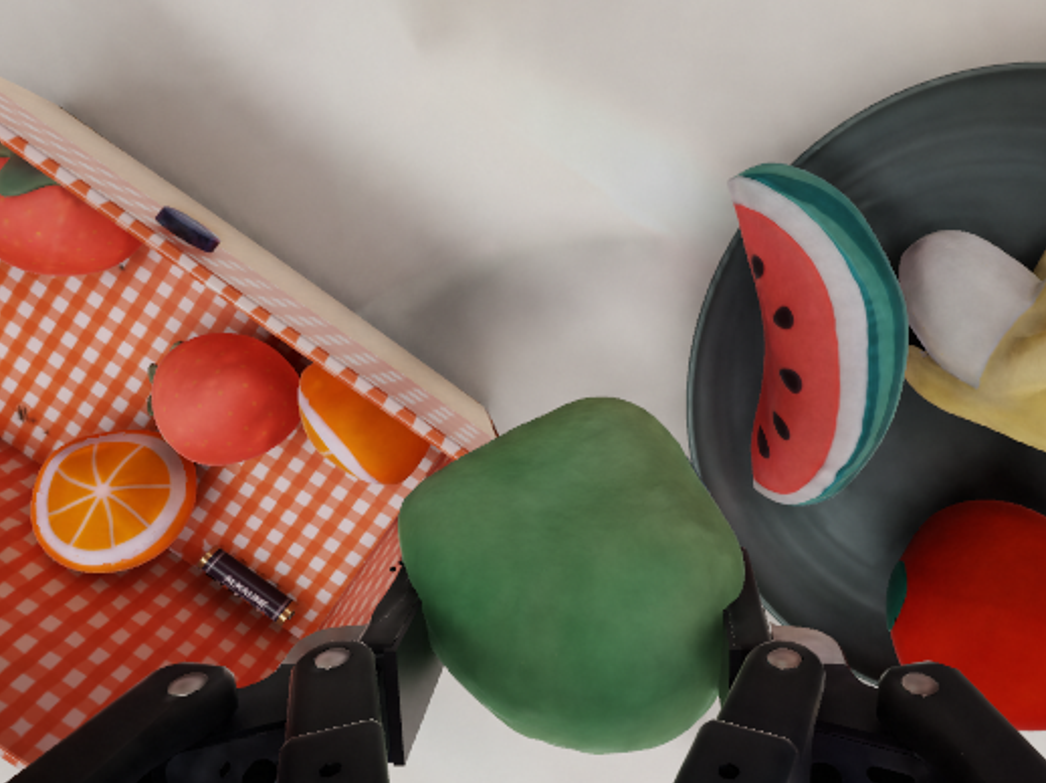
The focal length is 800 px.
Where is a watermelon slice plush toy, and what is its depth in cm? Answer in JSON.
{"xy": [849, 338], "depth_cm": 26.6}
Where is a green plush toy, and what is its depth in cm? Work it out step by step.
Pixel: (552, 560)
Opposite edges: (500, 436), (666, 744)
Size in pixels = sqrt((666 - 500)**2 + (744 - 436)**2) = 350 px
Actual size ~ 6.2 cm
Distance = focal length * actual size / size in pixels = 800 * 6.2 / 350 = 14.2 cm
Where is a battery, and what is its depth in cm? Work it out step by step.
Pixel: (255, 584)
Opposite edges: (206, 555), (292, 616)
Size in pixels = sqrt((292 - 206)**2 + (616 - 555)**2) = 105 px
Actual size ~ 4.5 cm
Distance = focal length * actual size / size in pixels = 800 * 4.5 / 105 = 34.3 cm
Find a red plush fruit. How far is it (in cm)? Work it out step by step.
Pixel: (198, 378)
Opposite edges: (224, 332), (224, 464)
Size in pixels = 464 - 332 = 132 px
Actual size ~ 5.1 cm
Distance = focal length * actual size / size in pixels = 800 * 5.1 / 132 = 30.9 cm
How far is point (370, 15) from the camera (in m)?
0.324
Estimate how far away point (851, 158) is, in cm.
31.1
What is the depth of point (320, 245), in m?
0.338
